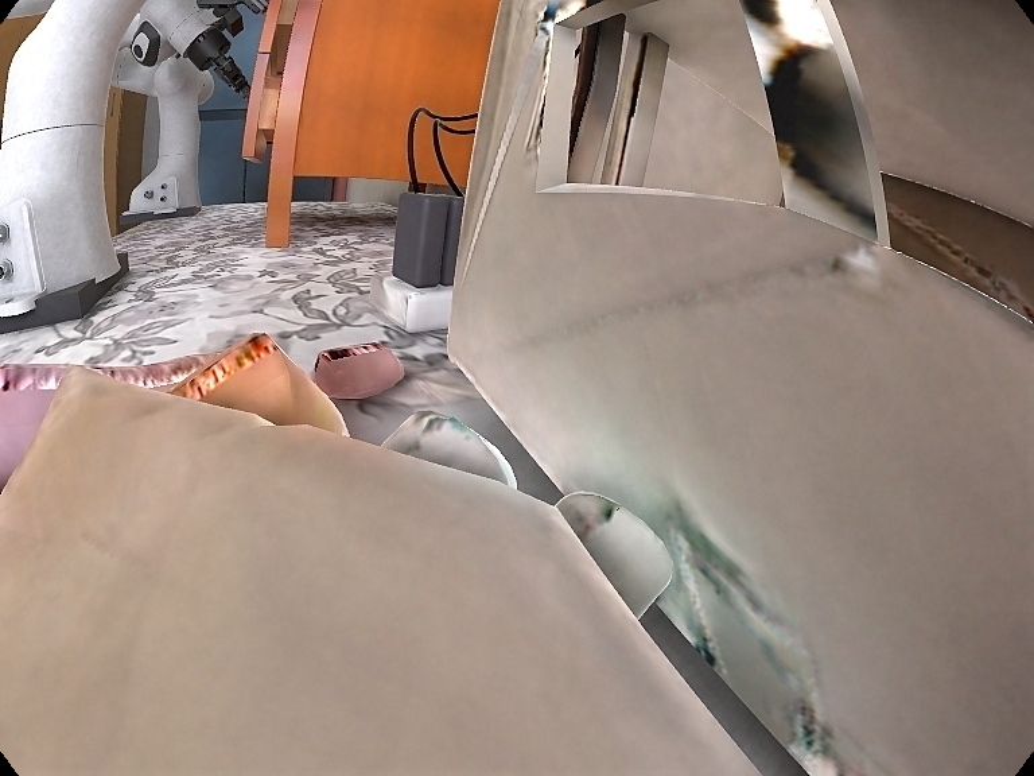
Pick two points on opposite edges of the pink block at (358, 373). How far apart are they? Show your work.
Actual span ≈ 2.4 cm
Endpoints: (355, 344), (361, 398)
Span in pixels = √((361 - 355)² + (398 - 344)²) = 54 px
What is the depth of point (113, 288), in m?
0.28
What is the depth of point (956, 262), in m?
0.16
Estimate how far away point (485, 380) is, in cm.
17.2
